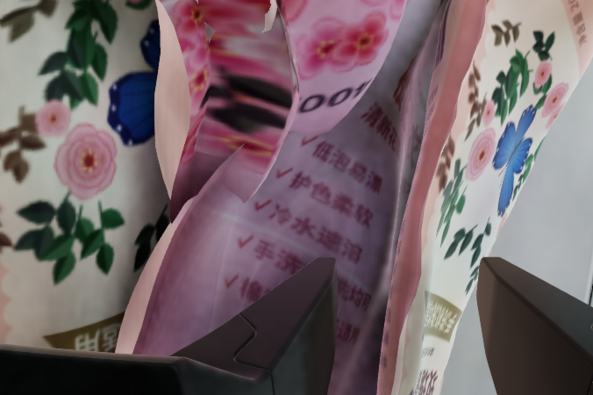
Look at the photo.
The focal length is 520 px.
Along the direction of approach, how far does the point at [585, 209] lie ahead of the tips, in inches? 5.2
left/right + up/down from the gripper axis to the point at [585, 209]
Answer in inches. right by 4.0, down by 1.2
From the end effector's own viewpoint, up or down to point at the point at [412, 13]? up
